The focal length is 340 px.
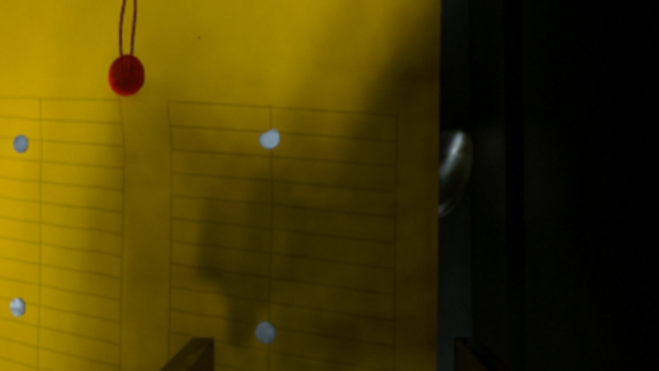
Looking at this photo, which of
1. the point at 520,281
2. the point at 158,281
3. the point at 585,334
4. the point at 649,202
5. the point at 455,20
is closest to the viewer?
the point at 649,202

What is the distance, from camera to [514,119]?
0.172 m

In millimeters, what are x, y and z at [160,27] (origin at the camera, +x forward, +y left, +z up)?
(140, 67, 63)

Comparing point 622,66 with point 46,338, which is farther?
point 46,338

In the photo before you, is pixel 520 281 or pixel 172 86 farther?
pixel 520 281

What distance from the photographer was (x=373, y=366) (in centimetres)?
12.4

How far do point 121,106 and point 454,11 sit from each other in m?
0.210

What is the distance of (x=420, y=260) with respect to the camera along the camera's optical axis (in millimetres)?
125

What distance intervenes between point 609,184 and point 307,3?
0.121m

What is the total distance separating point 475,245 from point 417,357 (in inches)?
4.54

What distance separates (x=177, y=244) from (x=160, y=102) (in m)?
0.058

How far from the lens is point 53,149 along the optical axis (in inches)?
6.12

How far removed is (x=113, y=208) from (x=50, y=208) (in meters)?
0.033

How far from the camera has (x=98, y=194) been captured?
149mm

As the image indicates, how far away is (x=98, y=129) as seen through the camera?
0.149 m

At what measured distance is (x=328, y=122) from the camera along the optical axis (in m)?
0.132

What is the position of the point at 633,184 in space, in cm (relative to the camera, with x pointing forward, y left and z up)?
(10.1, -8.8, 0.0)

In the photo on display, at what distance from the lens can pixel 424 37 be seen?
0.130 meters

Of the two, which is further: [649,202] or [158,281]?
[158,281]

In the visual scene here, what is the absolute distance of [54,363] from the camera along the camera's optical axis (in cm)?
15.0

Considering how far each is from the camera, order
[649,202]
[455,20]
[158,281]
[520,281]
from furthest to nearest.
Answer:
[455,20] > [520,281] > [158,281] > [649,202]

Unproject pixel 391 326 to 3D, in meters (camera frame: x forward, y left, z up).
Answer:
(0.124, -0.023, -0.052)

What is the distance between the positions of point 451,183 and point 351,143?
0.121 metres
